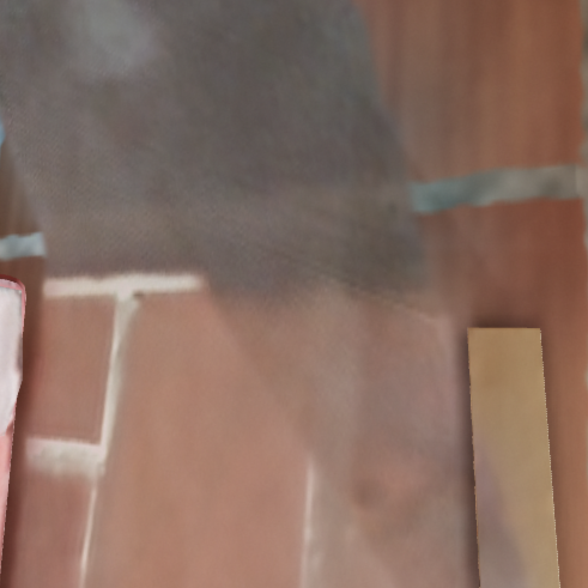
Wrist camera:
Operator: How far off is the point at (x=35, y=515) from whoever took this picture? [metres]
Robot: roughly 0.320 metres
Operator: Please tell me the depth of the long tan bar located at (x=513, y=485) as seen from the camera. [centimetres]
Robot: roughly 18.2 centimetres
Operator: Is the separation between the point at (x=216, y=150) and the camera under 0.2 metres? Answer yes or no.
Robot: no
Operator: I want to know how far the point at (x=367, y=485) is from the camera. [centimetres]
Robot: roughly 22.9 centimetres
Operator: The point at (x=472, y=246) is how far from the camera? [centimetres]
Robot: roughly 23.5 centimetres
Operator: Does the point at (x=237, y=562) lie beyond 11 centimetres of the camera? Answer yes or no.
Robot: yes
